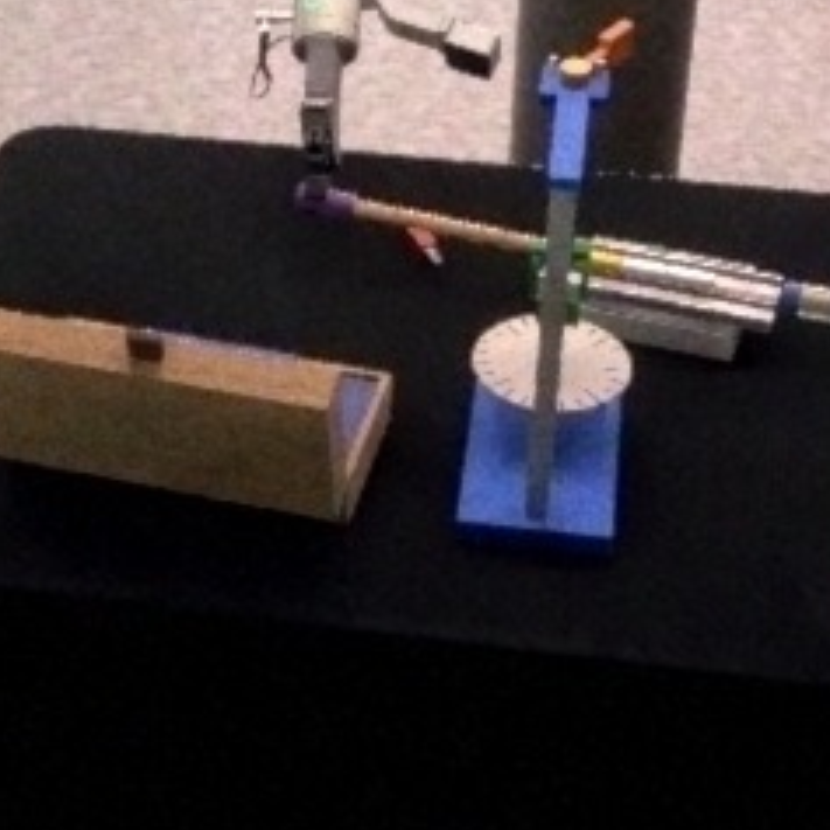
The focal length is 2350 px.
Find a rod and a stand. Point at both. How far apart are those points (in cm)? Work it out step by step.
Rod: pixel (337, 204), depth: about 188.7 cm
Stand: pixel (541, 481), depth: about 160.9 cm
Offset in the image plane: about 22.9 cm
Depth offset = 188.7 - 160.9 = 27.8 cm
Distance = sqrt(offset in the image plane^2 + depth offset^2) = sqrt(22.9^2 + 27.8^2) = 36.0 cm
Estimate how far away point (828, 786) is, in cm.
157.3
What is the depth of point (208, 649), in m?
1.61
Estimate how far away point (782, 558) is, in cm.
162.6
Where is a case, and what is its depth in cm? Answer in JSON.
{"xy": [61, 415], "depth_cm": 161.4}
